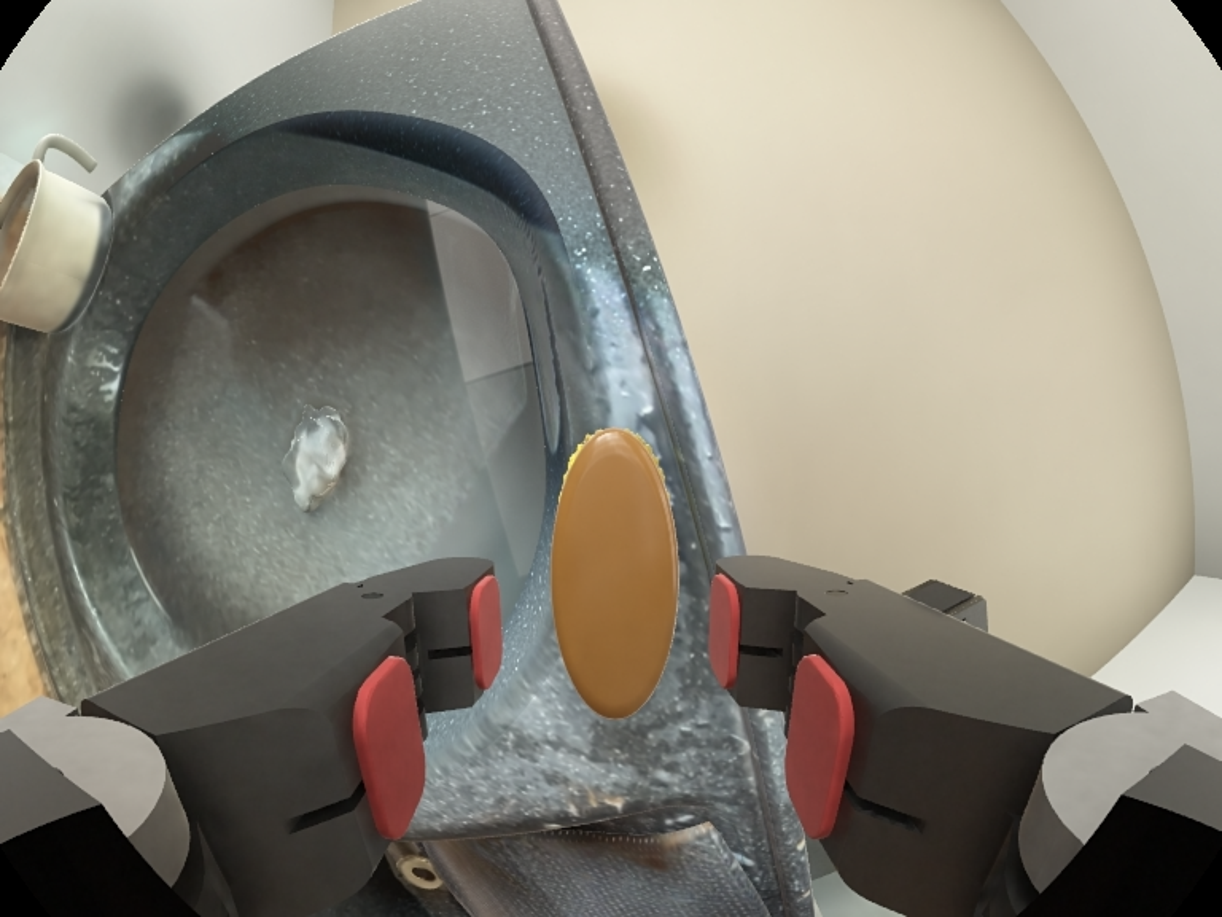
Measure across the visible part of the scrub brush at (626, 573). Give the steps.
Actual span ≈ 5.6 cm
Edges: (550, 573), (679, 573)
Apparent span = 679 - 550 = 129 px
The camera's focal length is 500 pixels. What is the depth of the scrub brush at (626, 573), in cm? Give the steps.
Depth = focal length * actual span / apparent span = 500 * 5.6 / 129 = 21.7 cm
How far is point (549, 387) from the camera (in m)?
0.28
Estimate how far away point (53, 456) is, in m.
0.25
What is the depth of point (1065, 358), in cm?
113.1
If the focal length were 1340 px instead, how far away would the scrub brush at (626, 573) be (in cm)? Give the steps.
Depth = focal length * actual span / apparent span = 1340 * 5.6 / 129 = 58.2 cm
